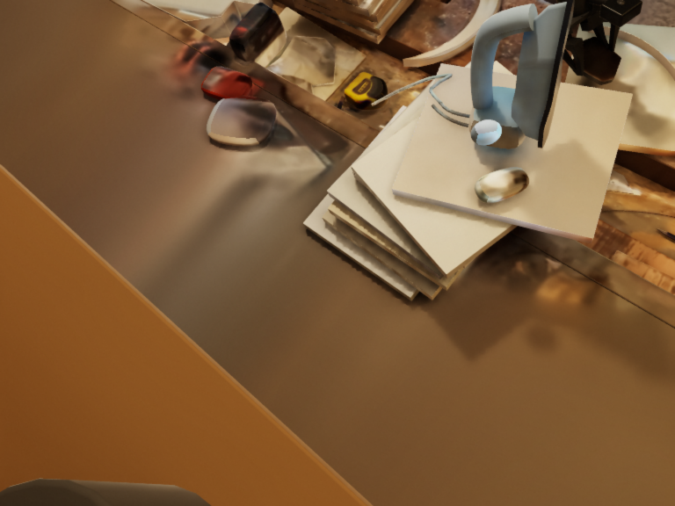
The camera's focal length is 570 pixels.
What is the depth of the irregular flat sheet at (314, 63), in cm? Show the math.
Physical span ≈ 12.6 cm
Endpoints: (286, 48), (333, 74)
Span in the image = √((333 - 286)² + (74 - 48)²) = 54 px
Distance from the camera = focal length × physical span / span in the image = 570 × 12.6 / 54 = 133.0 cm
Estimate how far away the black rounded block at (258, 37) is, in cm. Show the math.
Physical span ≈ 12.6 cm
Endpoints: (240, 58), (278, 15)
Span in the image = √((278 - 240)² + (58 - 15)²) = 57 px
Distance from the camera = focal length × physical span / span in the image = 570 × 12.6 / 57 = 126.0 cm
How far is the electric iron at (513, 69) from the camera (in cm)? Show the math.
Physical span ≈ 12.0 cm
Endpoints: (471, 62), (561, 78)
Span in the image = √((561 - 471)² + (78 - 62)²) = 91 px
Distance from the camera = focal length × physical span / span in the image = 570 × 12.0 / 91 = 75.2 cm
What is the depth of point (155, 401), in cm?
40.1
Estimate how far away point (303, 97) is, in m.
1.181
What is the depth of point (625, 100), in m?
0.846
